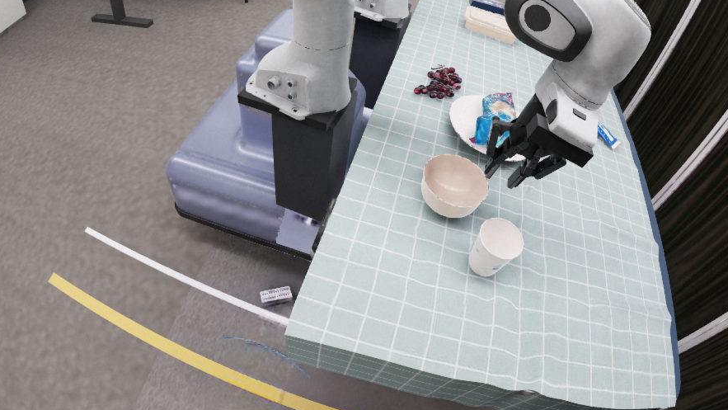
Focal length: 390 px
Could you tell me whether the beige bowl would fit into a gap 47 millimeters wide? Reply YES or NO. NO
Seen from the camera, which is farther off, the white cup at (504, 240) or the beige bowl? beige bowl
